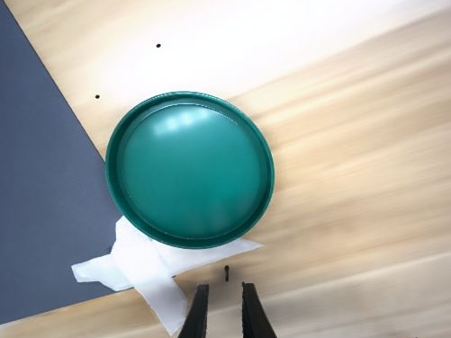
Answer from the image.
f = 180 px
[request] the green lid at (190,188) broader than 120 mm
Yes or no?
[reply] No
